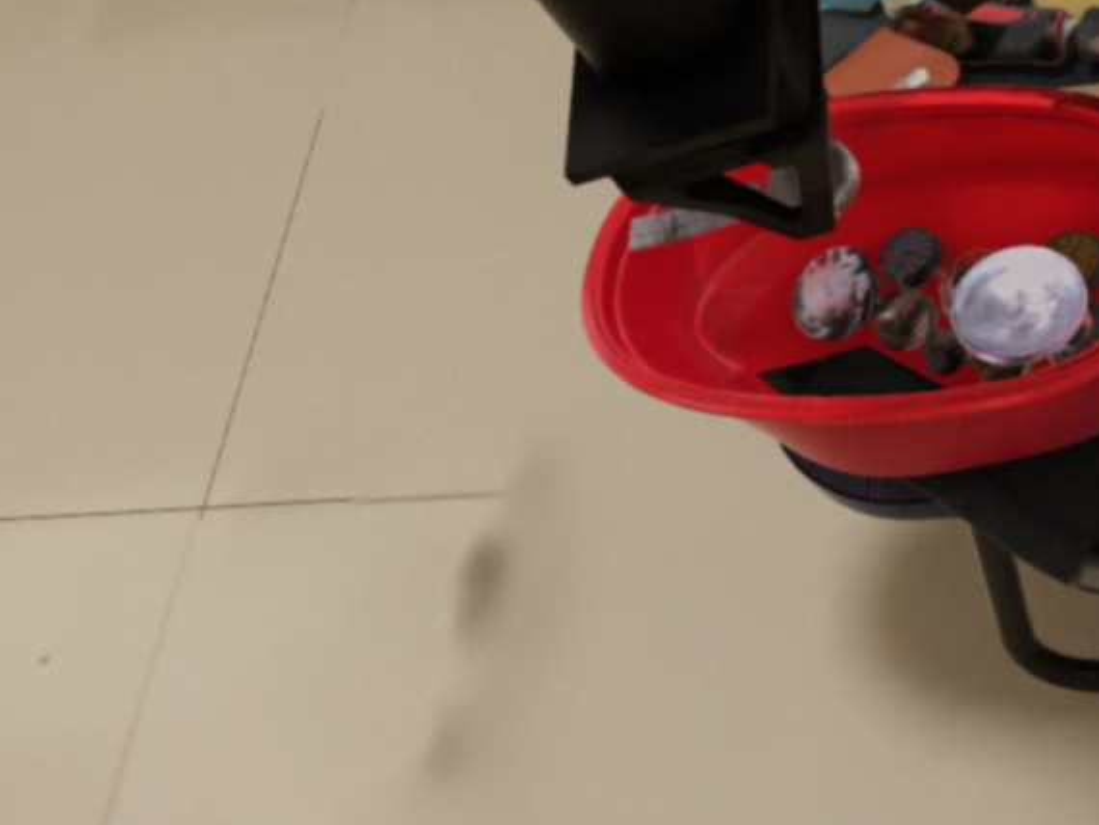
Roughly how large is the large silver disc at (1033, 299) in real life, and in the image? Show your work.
Physical span: about 4.5 cm
Opposite edges: (952, 327), (1085, 283)
Span in the image = sqrt((1085 - 952)^2 + (327 - 283)^2) = 140 px
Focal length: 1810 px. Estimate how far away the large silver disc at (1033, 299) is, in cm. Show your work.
Depth = focal length * physical span / span in the image = 1810 * 4.5 / 140 = 58.2 cm
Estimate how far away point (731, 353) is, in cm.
69.6
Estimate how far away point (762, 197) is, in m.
0.58
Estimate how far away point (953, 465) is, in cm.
61.9
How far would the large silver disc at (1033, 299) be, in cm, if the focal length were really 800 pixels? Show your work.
Depth = focal length * physical span / span in the image = 800 * 4.5 / 140 = 25.7 cm
